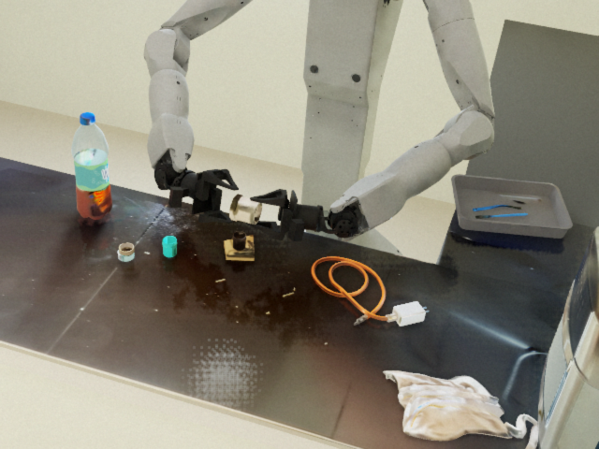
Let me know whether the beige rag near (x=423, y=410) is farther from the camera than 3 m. no
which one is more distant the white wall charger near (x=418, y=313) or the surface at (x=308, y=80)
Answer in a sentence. The surface at (x=308, y=80) is further away.
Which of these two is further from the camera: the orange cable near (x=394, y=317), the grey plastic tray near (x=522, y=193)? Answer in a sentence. That would be the grey plastic tray.
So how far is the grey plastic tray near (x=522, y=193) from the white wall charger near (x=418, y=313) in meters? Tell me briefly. roughly 0.66 m
